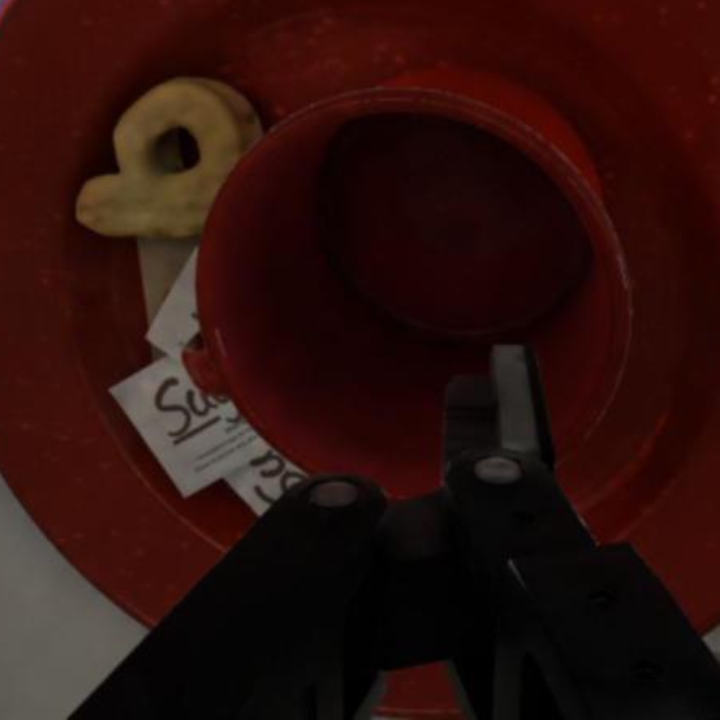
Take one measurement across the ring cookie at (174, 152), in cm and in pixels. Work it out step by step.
Physical span ≈ 5.1 cm
Opposite edges: (122, 235), (220, 81)
Span in the image = √((220 − 122)² + (235 − 81)²) = 183 px
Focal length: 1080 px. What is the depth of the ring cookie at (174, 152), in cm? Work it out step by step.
Depth = focal length × physical span ÷ span in the image = 1080 × 5.1 ÷ 183 = 30.1 cm
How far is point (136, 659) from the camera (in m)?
0.090
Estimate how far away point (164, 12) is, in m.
0.282
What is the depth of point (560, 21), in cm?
26.9
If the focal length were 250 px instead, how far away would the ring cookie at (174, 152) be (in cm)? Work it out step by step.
Depth = focal length × physical span ÷ span in the image = 250 × 5.1 ÷ 183 = 7.0 cm
